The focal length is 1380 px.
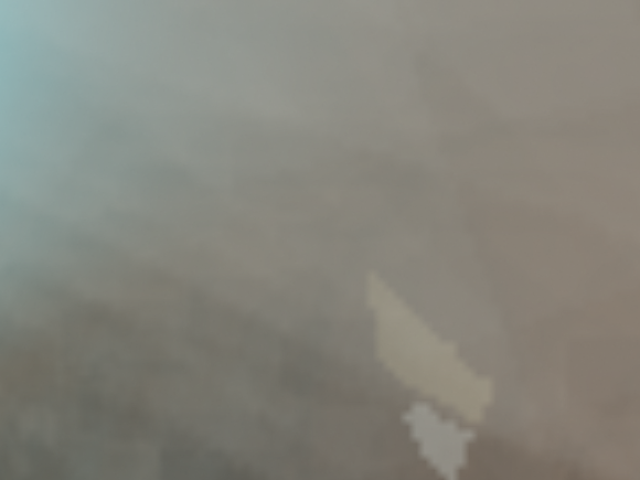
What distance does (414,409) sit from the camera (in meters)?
0.098

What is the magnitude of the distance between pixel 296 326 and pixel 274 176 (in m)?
0.012

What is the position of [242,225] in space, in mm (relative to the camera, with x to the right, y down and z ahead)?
(-6, -1, 102)

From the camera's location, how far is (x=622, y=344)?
10.1 centimetres

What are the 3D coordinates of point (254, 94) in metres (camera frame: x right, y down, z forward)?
(-0.005, -0.011, 0.107)

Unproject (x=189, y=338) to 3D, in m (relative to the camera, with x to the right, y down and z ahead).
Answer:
(-0.009, 0.007, 0.098)

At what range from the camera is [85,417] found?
95 millimetres

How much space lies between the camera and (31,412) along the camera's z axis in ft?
0.312

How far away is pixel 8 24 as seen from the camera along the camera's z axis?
10.7 centimetres

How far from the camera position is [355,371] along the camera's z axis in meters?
0.099

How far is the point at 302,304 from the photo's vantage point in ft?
0.329

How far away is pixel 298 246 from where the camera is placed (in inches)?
4.02

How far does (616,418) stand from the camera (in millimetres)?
99
